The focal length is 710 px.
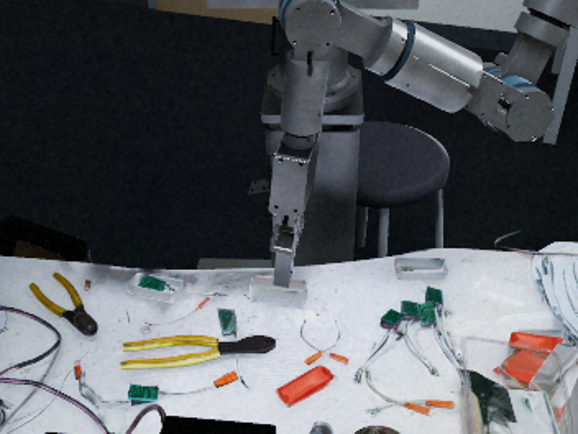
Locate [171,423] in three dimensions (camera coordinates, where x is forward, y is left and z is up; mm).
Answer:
(541, 90, -159)

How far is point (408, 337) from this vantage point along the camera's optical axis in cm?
89.0

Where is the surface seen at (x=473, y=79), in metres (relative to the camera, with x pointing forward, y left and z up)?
(0.794, -0.208, 0.152)

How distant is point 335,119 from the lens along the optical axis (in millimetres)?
1023

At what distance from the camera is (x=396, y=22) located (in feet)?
2.529

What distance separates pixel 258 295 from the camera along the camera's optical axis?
3.115ft

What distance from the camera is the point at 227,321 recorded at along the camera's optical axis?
0.913 m

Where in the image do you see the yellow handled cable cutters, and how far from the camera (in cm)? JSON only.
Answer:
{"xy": [245, 346], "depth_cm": 88.6}

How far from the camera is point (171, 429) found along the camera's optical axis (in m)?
0.536

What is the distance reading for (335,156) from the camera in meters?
1.067

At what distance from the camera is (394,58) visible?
0.769m
